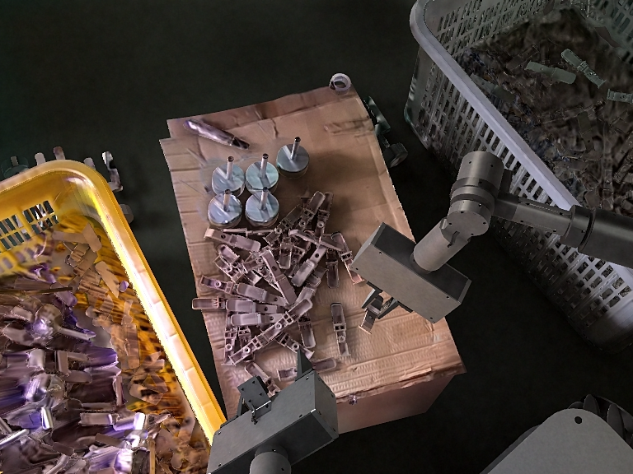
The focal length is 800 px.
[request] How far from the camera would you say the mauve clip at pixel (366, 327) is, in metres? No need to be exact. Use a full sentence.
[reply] From the viewpoint of this photo, the mauve clip at pixel (366, 327) is 1.2 m away.
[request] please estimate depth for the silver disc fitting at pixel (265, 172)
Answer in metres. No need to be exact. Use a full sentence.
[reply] The distance from the camera to the silver disc fitting at pixel (265, 172) is 1.5 m.
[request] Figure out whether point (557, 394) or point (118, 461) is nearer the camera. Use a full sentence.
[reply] Between point (118, 461) and point (557, 394), the one more in the foreground is point (118, 461).
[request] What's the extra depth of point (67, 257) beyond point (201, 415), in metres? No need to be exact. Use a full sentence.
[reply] The extra depth of point (67, 257) over point (201, 415) is 0.3 m.
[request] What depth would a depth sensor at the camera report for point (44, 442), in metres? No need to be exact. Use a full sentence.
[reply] Seen from the camera, point (44, 442) lies at a depth of 1.4 m.
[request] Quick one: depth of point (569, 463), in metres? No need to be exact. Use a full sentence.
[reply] In this image, the depth of point (569, 463) is roughly 1.3 m.
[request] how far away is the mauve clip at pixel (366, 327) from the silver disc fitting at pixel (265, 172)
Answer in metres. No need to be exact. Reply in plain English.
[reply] Straight-line distance, the silver disc fitting at pixel (265, 172) to the mauve clip at pixel (366, 327): 0.4 m.
